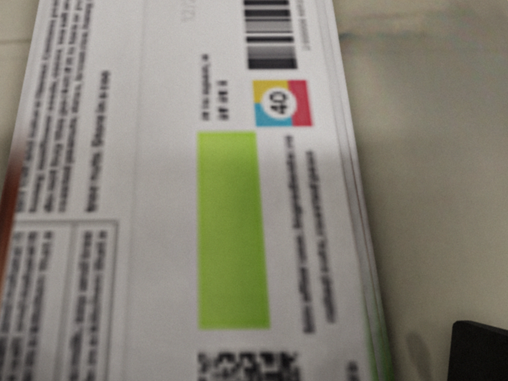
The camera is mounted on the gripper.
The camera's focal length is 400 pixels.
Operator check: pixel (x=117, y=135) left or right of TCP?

left

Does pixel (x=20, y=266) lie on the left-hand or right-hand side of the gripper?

left

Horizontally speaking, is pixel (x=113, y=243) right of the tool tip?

No.

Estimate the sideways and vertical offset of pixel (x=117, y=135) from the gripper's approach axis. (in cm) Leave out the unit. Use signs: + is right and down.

[-2.0, -3.8]

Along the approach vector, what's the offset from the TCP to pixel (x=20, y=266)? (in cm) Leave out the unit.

1.0

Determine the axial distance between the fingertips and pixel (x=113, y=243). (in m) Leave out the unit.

0.013

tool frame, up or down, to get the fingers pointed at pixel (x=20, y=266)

up

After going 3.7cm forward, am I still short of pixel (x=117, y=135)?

No.

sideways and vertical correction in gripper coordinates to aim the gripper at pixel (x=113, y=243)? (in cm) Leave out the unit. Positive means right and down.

[-1.9, -1.6]

